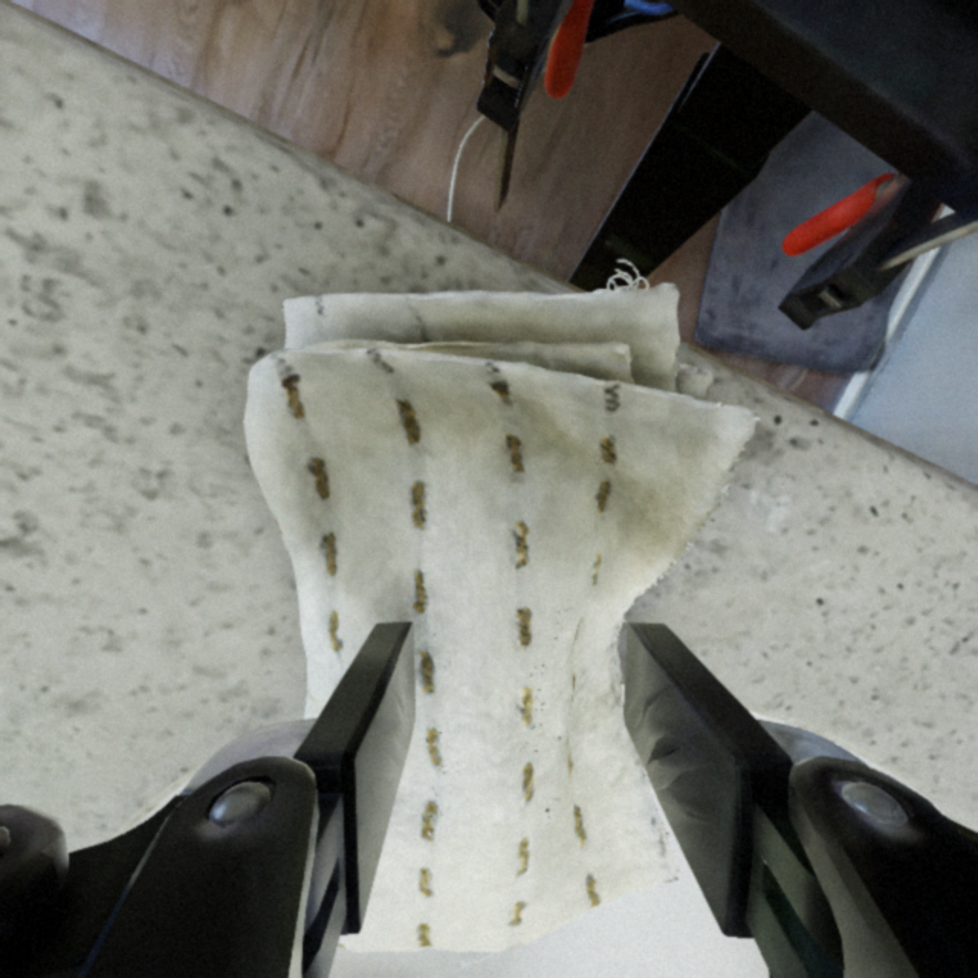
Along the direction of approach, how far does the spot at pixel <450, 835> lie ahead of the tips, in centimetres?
0.6cm
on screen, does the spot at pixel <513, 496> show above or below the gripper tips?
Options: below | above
above
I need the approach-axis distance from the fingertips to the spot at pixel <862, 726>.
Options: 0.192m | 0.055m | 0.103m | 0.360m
0.055m
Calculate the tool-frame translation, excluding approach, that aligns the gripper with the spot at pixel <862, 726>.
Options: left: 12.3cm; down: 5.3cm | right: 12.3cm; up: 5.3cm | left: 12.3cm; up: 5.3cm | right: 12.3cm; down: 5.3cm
right: 12.3cm; down: 5.3cm
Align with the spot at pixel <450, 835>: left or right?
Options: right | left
left
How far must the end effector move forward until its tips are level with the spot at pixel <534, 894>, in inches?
0.5in
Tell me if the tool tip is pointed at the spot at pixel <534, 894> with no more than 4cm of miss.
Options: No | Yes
No
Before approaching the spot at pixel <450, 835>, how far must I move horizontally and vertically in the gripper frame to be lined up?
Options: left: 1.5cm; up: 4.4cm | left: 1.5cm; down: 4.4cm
left: 1.5cm; down: 4.4cm
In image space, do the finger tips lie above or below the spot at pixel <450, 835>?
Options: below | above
above
